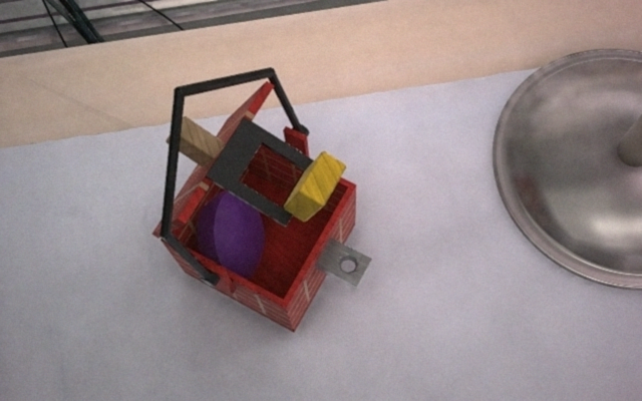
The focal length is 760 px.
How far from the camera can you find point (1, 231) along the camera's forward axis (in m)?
0.44

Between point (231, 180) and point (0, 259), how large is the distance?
196 millimetres

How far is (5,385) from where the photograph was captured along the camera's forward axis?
0.41 m

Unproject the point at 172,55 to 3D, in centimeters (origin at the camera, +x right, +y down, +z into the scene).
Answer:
(-9.7, -9.4, 49.8)

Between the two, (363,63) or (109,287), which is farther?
(363,63)

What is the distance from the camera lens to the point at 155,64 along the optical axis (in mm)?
496

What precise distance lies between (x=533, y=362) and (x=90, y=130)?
29.7 cm

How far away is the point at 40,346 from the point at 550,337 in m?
0.27

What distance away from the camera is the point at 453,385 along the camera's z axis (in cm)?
39.8

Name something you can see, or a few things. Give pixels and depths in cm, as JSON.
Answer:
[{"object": "red basket", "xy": [238, 164], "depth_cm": 30.7}]

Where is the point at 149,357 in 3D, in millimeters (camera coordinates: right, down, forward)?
(-91, 84, 408)

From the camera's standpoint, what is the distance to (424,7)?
50.5cm

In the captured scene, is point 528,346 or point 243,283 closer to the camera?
point 243,283

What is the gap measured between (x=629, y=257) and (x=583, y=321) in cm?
4.3

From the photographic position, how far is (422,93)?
1.505ft

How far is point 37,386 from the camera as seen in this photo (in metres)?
0.40

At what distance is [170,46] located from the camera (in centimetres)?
50.0

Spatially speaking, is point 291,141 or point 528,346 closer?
point 291,141
